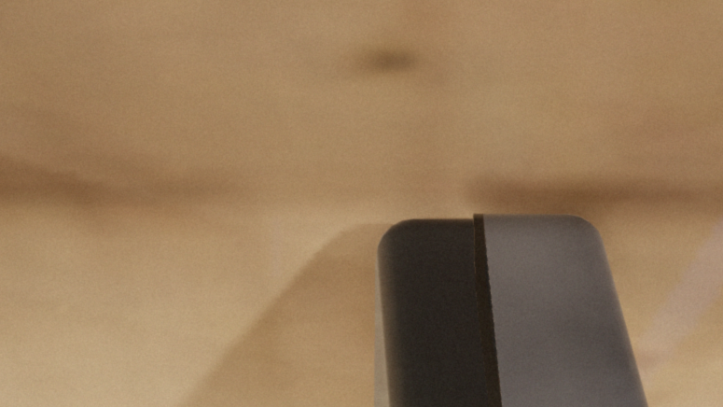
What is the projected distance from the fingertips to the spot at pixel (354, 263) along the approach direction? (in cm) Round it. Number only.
1
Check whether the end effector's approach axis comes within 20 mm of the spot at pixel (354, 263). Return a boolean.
True
